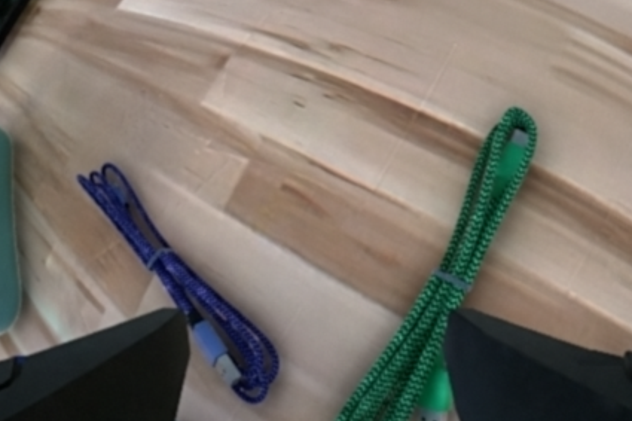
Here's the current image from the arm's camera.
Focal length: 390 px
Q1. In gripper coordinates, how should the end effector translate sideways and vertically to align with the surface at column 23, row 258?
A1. It's 22.2 cm left and 4.0 cm down.

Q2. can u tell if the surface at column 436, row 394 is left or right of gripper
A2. The surface at column 436, row 394? right.

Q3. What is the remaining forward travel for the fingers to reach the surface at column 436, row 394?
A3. Approx. 6.1 cm.

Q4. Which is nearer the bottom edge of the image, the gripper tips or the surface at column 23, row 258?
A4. The gripper tips are closer to the bottom edge than the surface at column 23, row 258.

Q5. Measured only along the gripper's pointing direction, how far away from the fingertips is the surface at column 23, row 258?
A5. Looks like 16.4 cm.

